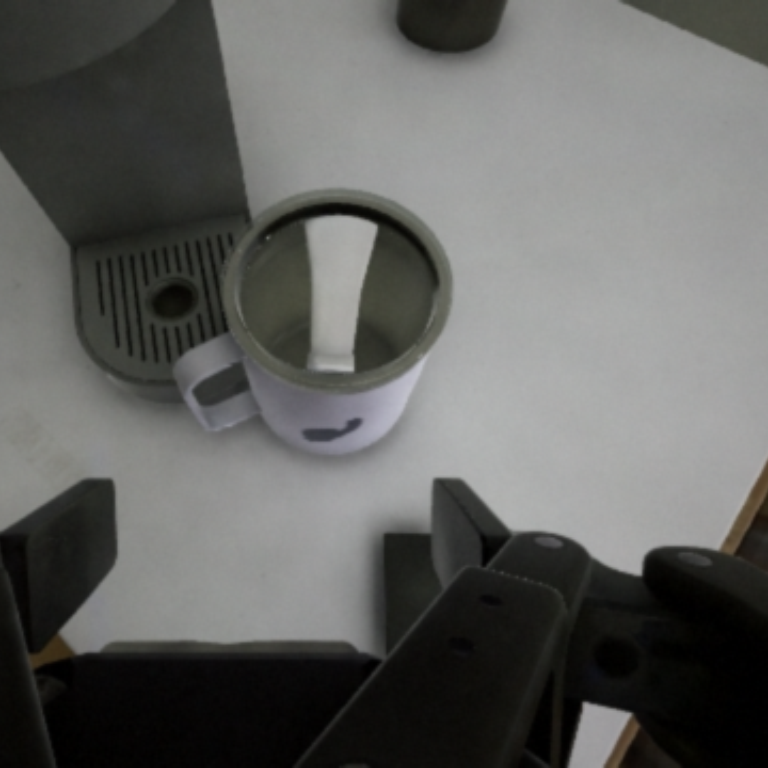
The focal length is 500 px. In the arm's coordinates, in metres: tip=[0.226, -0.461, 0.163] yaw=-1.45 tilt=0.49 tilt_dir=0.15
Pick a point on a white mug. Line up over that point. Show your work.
White mug: at (284, 400)
Spot straight below the gripper: (299, 544)
Offset right in the picture ≈ -0.004 m
Offset up in the picture ≈ 0.051 m
Picture right, in the arm's axes = (cos(yaw), sin(yaw)) = (cos(-1.45), sin(-1.45)) = (0.121, -0.993)
Picture up, in the arm's axes = (-sin(yaw), cos(yaw)) = (0.993, 0.121)
Move = offset right × picture right + offset up × picture up = -0.004 × (0.121, -0.993) + 0.051 × (0.993, 0.121) = (0.050, 0.010) m
Goal = tip + move = (0.226, -0.461) + (0.050, 0.010) = (0.276, -0.451) m
Distance to move = √(0.050² + 0.010²) = 0.051 m
Lined up before moving (within 0.02 m)? 0.051 ≥ 0.02, so no
